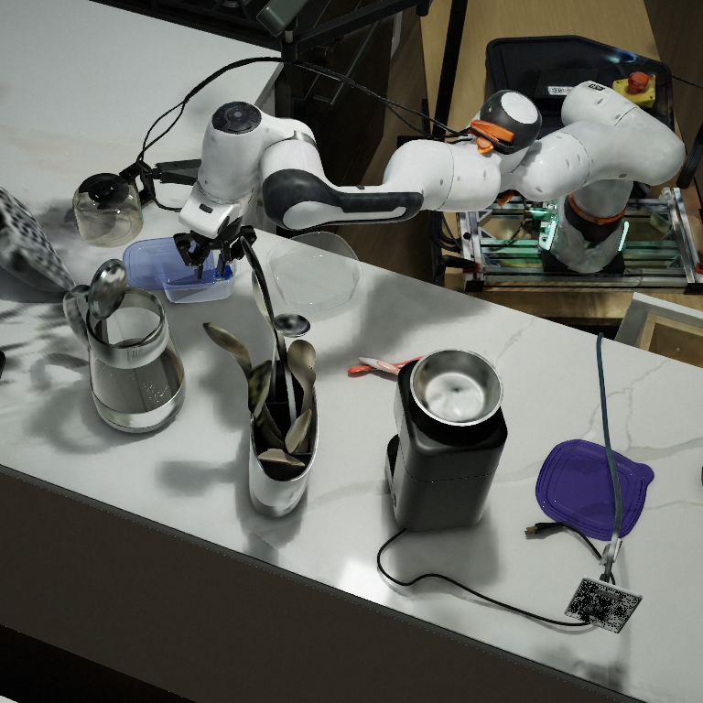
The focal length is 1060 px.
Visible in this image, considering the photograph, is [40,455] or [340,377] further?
[340,377]

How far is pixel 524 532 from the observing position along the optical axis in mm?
1692

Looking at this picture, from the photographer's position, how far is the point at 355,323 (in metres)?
1.928

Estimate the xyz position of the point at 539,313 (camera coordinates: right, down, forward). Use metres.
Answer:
(0.394, -0.079, 2.210)

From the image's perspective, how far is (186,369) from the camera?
6.074 feet

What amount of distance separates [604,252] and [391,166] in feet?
2.326

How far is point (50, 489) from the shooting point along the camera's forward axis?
68.03 inches

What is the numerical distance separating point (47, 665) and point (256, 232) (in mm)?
1166

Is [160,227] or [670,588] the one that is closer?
[670,588]

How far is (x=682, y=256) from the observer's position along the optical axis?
2.268 m

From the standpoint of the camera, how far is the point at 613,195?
2.048m

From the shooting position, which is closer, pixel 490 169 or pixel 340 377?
pixel 490 169

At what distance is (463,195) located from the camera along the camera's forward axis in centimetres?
168.7

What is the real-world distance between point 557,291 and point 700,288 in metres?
0.302

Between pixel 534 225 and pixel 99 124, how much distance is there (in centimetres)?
94.6

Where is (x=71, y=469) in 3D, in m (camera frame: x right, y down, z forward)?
(-0.457, 0.192, 1.726)

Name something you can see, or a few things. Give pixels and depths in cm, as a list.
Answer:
- steel bowl [458,378]: 156.1 cm
- glass jug [114,323]: 174.1 cm
- spoon [241,358]: 156.5 cm
- clear container [317,286]: 197.2 cm
- utensil [300,348]: 164.7 cm

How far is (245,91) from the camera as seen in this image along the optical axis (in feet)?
7.491
